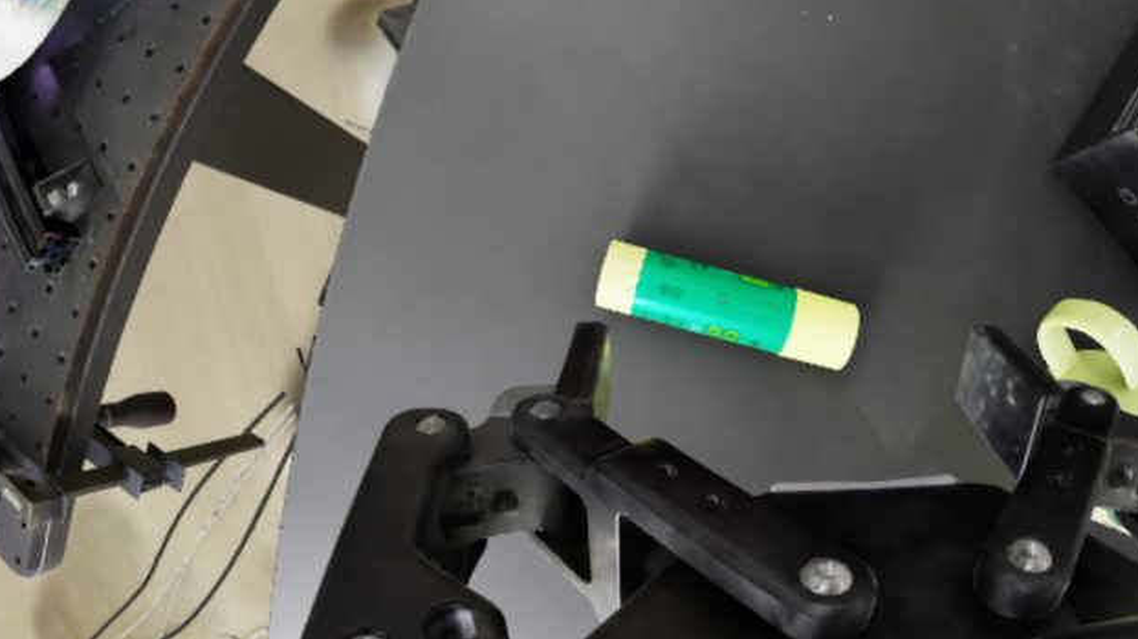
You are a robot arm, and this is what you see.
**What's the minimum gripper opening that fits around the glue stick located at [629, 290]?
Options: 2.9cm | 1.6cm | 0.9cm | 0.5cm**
2.9cm

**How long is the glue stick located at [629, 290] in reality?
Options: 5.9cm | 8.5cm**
8.5cm

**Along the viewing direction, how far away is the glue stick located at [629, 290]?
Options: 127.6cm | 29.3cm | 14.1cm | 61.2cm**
29.3cm

